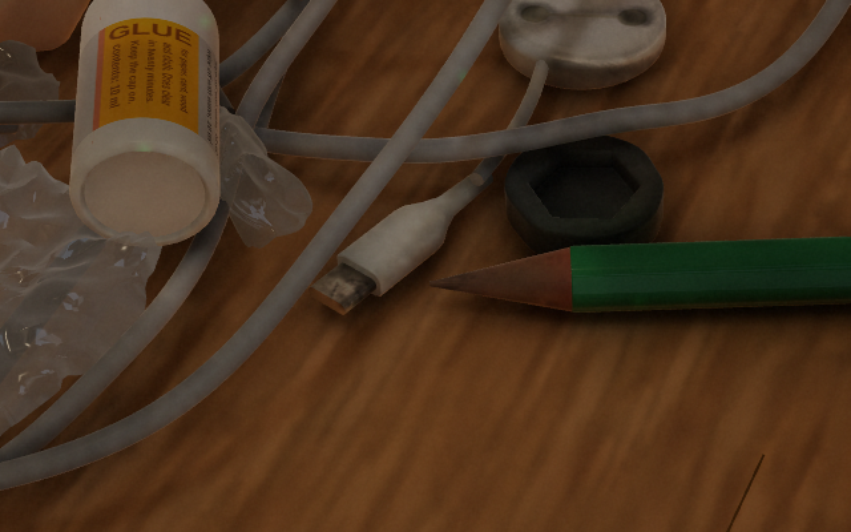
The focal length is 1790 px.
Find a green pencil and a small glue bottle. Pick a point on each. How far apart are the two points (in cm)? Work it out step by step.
Green pencil: pixel (628, 267), depth ≈ 28.4 cm
Small glue bottle: pixel (173, 181), depth ≈ 27.8 cm
Gap across the image ≈ 7.3 cm
Depth gap = 28.4 - 27.8 = 0.6 cm
Total distance = √(gap across the image² + depth gap²) = √(7.3² + 0.6²) = 7.3 cm
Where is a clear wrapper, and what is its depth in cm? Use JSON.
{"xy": [261, 200], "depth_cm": 30.0}
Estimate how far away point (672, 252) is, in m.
0.285
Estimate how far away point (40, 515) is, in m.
0.269
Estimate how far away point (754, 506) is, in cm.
26.1
